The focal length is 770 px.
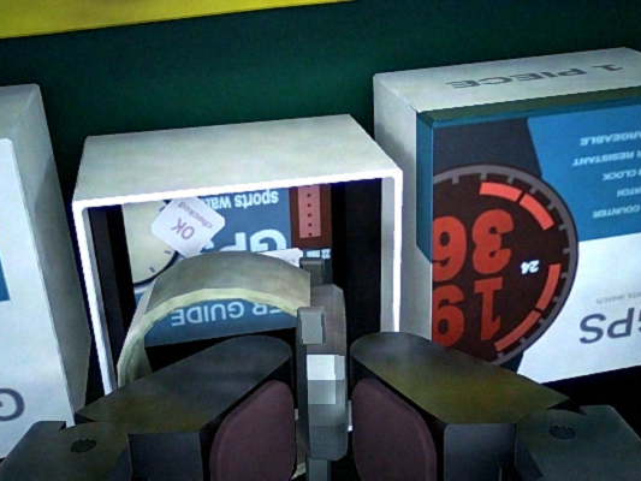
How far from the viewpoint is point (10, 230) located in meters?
0.206

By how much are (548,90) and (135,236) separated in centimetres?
15.0

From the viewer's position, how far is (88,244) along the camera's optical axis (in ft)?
0.713

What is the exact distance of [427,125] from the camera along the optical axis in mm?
224

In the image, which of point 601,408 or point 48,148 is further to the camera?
point 48,148

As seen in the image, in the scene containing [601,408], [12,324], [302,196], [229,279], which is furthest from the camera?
[302,196]

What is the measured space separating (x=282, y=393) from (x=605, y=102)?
0.428 feet

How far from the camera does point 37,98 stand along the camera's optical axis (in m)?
0.246

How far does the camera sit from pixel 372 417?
177 mm

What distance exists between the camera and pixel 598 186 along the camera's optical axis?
240mm

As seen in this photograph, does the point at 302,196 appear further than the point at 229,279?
Yes

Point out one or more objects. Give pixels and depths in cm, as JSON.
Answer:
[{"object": "white label", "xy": [185, 224], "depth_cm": 27.8}, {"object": "buckled wristwatch", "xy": [224, 278], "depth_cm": 18.3}]

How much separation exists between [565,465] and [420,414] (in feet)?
0.111

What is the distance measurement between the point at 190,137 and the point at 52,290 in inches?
2.70

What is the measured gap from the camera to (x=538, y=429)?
0.493 ft

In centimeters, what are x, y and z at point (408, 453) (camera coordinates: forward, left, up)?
(16.6, -1.9, -4.6)

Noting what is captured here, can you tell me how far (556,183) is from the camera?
0.236 metres

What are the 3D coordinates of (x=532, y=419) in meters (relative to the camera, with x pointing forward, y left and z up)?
(0.154, -0.042, -0.036)
